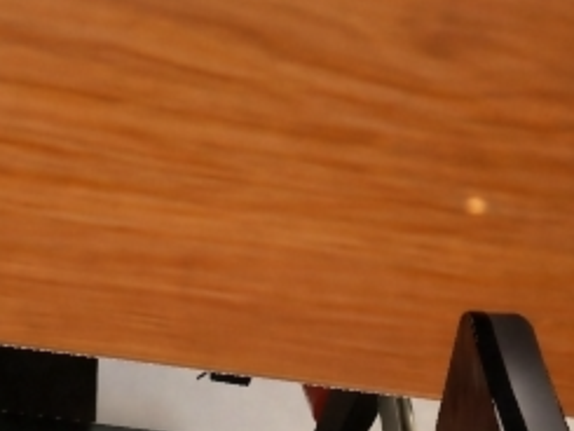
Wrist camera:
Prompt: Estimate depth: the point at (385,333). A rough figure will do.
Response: Around 35 cm

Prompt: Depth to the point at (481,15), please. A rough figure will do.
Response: Around 27 cm

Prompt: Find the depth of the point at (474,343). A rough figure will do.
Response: Around 13 cm

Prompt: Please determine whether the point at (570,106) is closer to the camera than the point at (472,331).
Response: No

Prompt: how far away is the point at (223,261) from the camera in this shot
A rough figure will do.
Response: Around 32 cm

